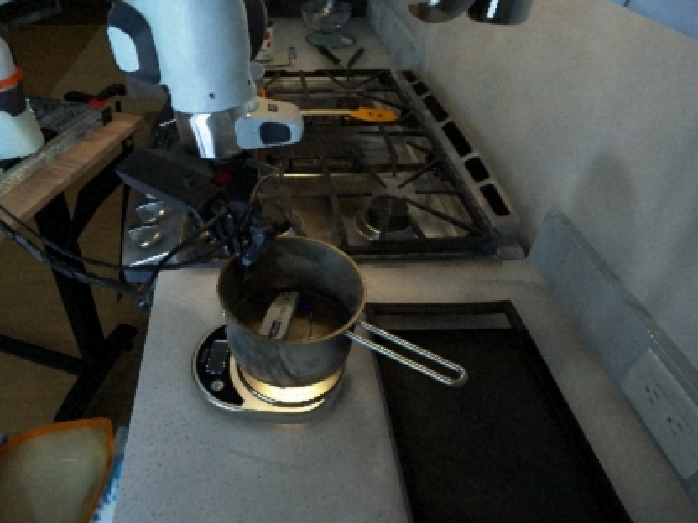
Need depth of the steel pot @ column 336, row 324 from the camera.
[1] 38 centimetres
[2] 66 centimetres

[2] 66 centimetres

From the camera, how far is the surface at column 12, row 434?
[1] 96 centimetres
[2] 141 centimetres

[2] 141 centimetres

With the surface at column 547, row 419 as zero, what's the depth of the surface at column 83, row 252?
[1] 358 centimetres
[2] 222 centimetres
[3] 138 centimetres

[3] 138 centimetres

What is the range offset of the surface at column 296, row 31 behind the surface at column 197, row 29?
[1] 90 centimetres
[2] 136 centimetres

[2] 136 centimetres

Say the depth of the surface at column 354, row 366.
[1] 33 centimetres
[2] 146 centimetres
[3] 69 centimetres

[3] 69 centimetres

